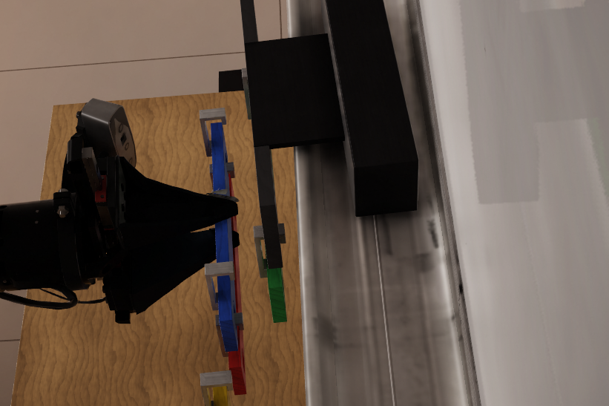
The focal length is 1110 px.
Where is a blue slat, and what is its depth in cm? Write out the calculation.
Location: (222, 238)
Edges: (216, 223), (225, 350)
Size in the image = √((225 - 216)² + (350 - 223)²) = 127 px
Actual size ≈ 8.0 cm
Depth = focal length × actual size / size in the image = 1110 × 8.0 / 127 = 69.9 cm
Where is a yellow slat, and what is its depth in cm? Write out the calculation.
Location: (221, 388)
Edges: (201, 388), (232, 388)
Size in the image = 232 - 201 = 31 px
Actual size ≈ 1.7 cm
Depth = focal length × actual size / size in the image = 1110 × 1.7 / 31 = 60.9 cm
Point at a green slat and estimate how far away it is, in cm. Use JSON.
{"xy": [273, 290], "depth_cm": 61.8}
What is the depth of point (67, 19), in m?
2.186
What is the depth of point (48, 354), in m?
0.942
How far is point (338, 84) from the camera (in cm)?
58.5
